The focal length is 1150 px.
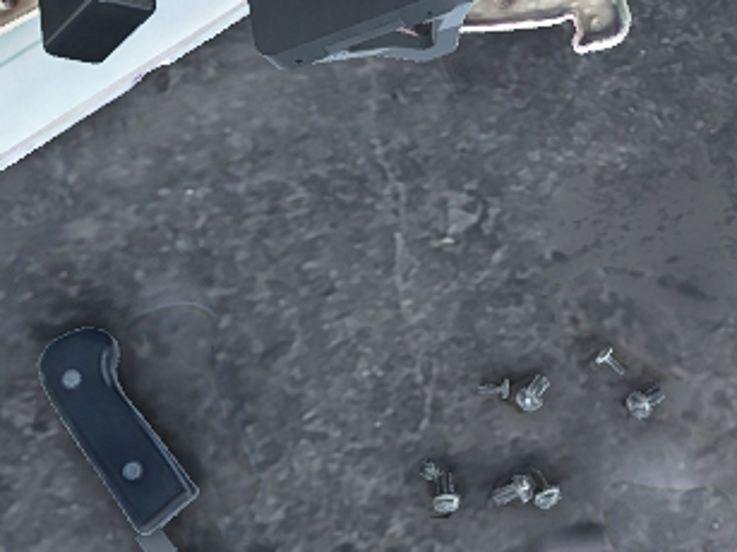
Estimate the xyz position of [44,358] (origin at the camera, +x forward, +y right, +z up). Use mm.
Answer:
(470, -129, -33)

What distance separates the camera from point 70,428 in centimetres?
46.3

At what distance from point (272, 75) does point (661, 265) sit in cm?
19.2

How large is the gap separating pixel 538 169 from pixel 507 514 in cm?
14.8

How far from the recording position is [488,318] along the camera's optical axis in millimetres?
485

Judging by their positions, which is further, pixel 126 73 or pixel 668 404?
pixel 126 73

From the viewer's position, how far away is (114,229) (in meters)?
0.503

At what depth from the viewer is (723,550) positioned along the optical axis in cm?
45.4

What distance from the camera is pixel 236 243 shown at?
0.499 meters

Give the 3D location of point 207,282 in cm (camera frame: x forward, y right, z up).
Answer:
(49.4, -6.8, -0.2)

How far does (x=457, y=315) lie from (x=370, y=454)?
0.222 feet

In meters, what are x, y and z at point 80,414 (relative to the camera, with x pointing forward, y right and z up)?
(0.463, -0.112, -0.054)

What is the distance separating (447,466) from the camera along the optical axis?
468 mm

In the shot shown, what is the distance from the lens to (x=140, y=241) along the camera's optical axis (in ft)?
1.642

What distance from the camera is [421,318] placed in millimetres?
486

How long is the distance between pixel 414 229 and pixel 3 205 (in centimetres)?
17.8

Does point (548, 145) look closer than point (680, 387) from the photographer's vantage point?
No

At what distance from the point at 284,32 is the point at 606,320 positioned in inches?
7.93

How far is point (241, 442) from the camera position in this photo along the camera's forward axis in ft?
1.555

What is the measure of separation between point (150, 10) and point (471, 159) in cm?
17.7
